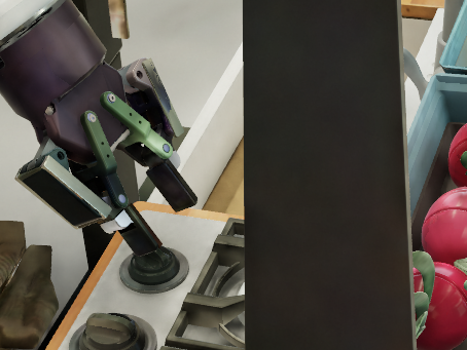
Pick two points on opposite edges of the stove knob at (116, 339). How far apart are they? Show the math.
Actual size ≈ 4.3 cm
Edge pixels: (80, 339), (145, 339)
Apparent size = 145 - 80 = 65 px
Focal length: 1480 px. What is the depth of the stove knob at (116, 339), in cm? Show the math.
Depth = focal length * actual size / apparent size = 1480 * 4.3 / 65 = 97.9 cm
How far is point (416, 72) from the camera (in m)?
1.10
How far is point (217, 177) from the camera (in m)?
1.27
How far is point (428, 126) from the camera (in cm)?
91.4
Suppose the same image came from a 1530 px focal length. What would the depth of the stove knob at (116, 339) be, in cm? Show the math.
Depth = focal length * actual size / apparent size = 1530 * 4.3 / 65 = 101.2 cm
